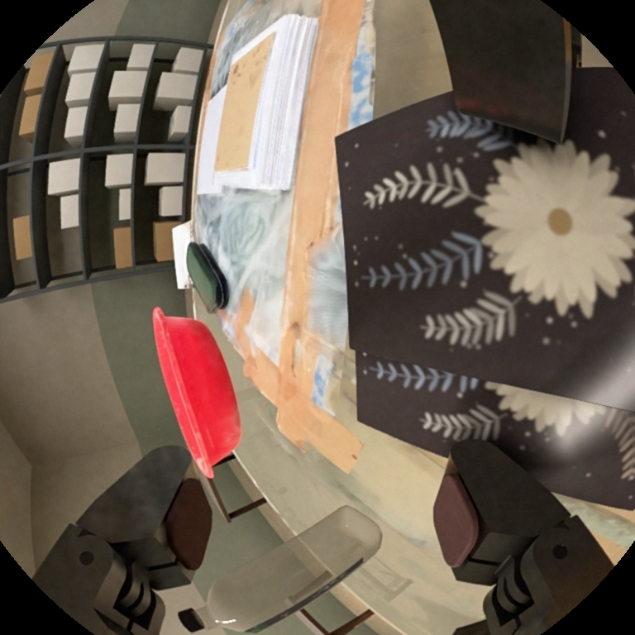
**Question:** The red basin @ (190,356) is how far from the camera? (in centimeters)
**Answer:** 44.8 cm

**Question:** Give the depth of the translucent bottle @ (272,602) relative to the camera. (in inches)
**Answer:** 5.6 in

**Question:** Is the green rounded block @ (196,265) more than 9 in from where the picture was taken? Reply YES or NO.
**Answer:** YES

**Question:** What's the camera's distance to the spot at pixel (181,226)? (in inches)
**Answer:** 24.6 in

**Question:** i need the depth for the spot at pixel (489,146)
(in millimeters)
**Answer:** 70 mm

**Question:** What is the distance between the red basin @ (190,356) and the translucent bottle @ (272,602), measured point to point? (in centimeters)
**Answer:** 40.8 cm

